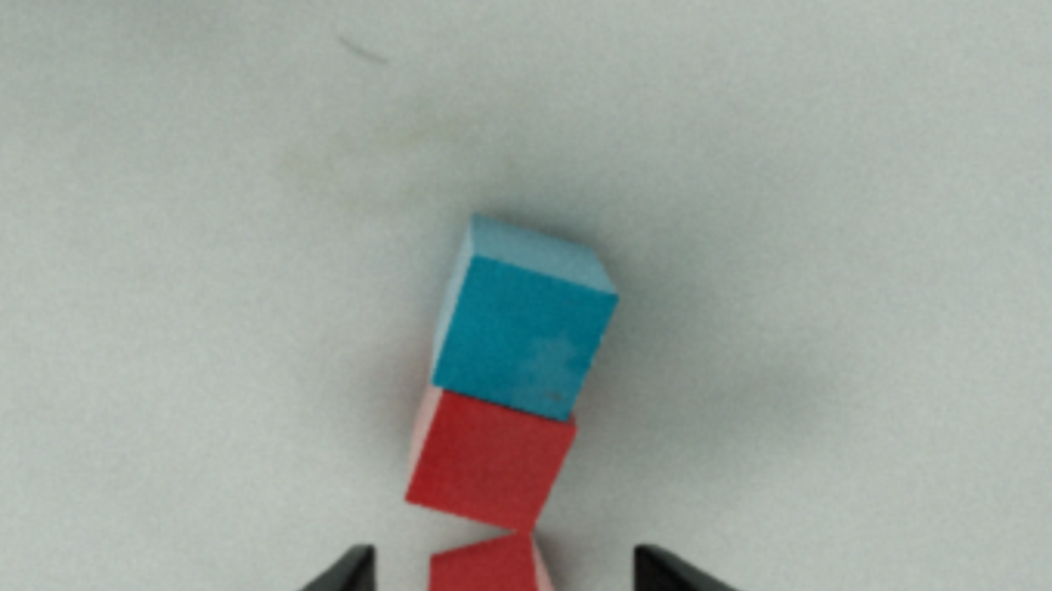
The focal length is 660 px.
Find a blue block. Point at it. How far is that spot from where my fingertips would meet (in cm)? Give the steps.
Where the fingertips would meet: at (503, 588), depth ~ 16.8 cm
Blue block: at (502, 310), depth ~ 17.1 cm
Ahead = object depth - fingertip depth = 17.1 - 16.8 = 0.3 cm
Right of the fingertips ~ 0.0 cm
Down from the fingertips ~ -7.0 cm
Straight-line distance = sqrt(ahead**2 + right**2 + down**2) = sqrt(0.3**2 + 0.0**2 + (-7.0)**2) = 7.0 cm
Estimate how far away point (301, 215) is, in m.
0.204
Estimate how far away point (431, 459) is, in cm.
18.7
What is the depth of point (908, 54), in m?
0.183
